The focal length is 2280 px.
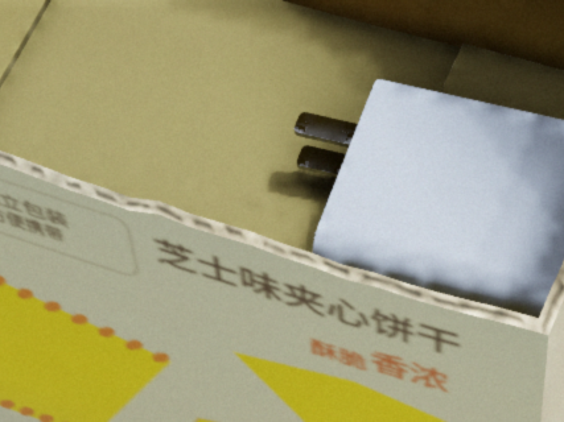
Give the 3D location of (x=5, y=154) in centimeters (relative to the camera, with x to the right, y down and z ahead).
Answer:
(-5.0, -1.0, 41.7)

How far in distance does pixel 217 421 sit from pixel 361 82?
5.02 inches

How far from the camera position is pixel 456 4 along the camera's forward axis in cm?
55.7

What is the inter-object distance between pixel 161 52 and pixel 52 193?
6.37 inches

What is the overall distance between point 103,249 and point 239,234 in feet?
0.111

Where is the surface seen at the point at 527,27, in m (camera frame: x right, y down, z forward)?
(0.060, -0.045, 0.553)

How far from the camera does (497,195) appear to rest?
0.506 meters

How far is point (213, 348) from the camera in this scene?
44.2 cm

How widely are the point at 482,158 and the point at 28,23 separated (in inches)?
5.24

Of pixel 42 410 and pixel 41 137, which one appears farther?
pixel 41 137

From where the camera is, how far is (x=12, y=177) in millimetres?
418

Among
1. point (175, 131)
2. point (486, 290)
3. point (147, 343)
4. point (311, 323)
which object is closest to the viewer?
point (311, 323)

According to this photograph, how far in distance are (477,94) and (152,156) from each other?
81 mm

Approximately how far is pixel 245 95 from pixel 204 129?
0.047 feet

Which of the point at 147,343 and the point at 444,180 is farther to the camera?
the point at 444,180

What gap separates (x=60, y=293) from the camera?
44.9cm

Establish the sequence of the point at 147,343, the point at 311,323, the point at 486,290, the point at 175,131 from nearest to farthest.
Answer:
the point at 311,323
the point at 147,343
the point at 486,290
the point at 175,131

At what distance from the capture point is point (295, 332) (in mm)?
424

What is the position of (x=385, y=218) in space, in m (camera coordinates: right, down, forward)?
(0.023, 0.002, 0.504)

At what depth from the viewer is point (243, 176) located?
1.806ft

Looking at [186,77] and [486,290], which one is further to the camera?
[186,77]

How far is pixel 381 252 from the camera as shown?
0.500 meters

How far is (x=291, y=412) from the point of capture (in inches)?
17.74
